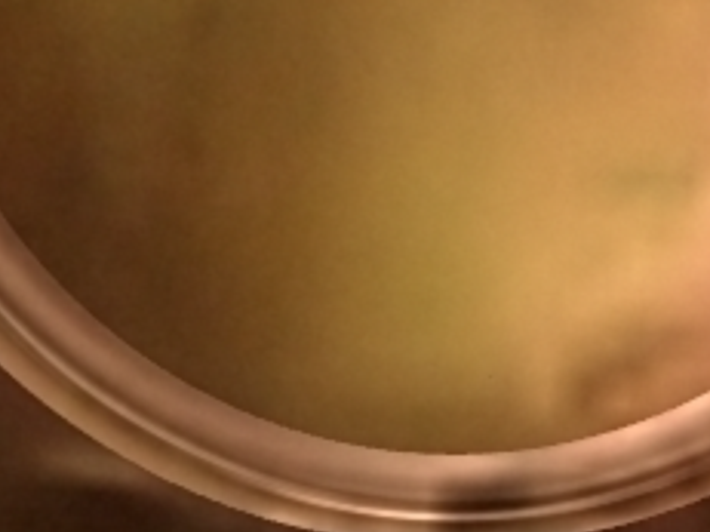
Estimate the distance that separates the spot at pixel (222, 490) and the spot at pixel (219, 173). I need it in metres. About 0.025 metres.
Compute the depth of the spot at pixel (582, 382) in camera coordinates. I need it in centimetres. About 9.8 centimetres.
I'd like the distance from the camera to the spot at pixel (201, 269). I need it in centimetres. About 9.7 centimetres.
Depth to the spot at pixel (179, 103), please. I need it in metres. About 0.093 metres.
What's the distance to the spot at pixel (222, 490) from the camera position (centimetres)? About 10.0 centimetres.
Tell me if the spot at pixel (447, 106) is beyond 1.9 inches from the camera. Yes.
